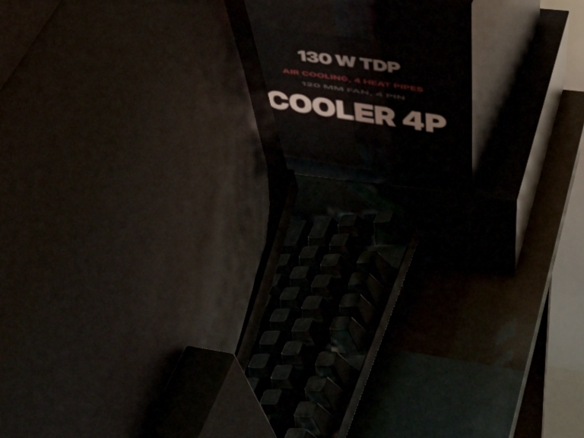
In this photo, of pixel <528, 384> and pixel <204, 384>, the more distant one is pixel <528, 384>.
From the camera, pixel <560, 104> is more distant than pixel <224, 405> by 45.6 centimetres.
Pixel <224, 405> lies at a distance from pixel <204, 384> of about 1.2 centimetres.
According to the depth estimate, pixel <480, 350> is 77.4 centimetres from the camera.
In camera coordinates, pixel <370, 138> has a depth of 79.4 centimetres.
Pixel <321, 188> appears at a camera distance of 82.1 centimetres.
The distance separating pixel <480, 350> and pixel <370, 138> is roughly 15.2 centimetres.
